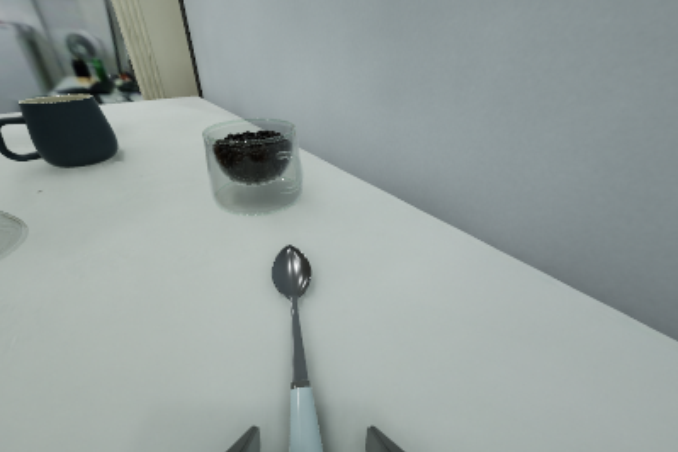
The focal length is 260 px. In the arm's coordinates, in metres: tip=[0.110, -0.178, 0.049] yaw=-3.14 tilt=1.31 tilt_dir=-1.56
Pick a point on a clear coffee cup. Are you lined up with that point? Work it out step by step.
Clear coffee cup: pixel (254, 167)
Where the gripper would land if it went straight down: (313, 443)
Offset right in the picture ≈ -0.048 m
Offset up in the picture ≈ 0.177 m
Picture right, in the arm's axes = (cos(yaw), sin(yaw)) = (cos(-3.14), sin(-3.14)) = (-1.000, -0.002)
Picture up, in the arm's axes = (-sin(yaw), cos(yaw)) = (0.002, -1.000)
Move = offset right × picture right + offset up × picture up = -0.048 × (-1.000, -0.002) + 0.177 × (0.002, -1.000) = (0.048, -0.177) m
New position = tip + move = (0.110, -0.178) + (0.048, -0.177) = (0.158, -0.355) m
Length of the move = √(0.048² + (-0.177)²) = 0.183 m
Lined up (within 0.02 m)? 0.183 ≥ 0.02, so no
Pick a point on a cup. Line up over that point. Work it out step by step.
Cup: pixel (80, 129)
Where the gripper would land if it went straight down: (313, 443)
Offset right in the picture ≈ -0.305 m
Offset up in the picture ≈ 0.319 m
Picture right, in the arm's axes = (cos(yaw), sin(yaw)) = (cos(-3.14), sin(-3.14)) = (-1.000, -0.002)
Picture up, in the arm's axes = (-sin(yaw), cos(yaw)) = (0.002, -1.000)
Move = offset right × picture right + offset up × picture up = -0.305 × (-1.000, -0.002) + 0.319 × (0.002, -1.000) = (0.306, -0.318) m
New position = tip + move = (0.110, -0.178) + (0.306, -0.318) = (0.416, -0.496) m
Length of the move = √(0.306² + (-0.318)²) = 0.441 m
Lined up to begin with (within 0.02 m)? 0.441 ≥ 0.02, so no
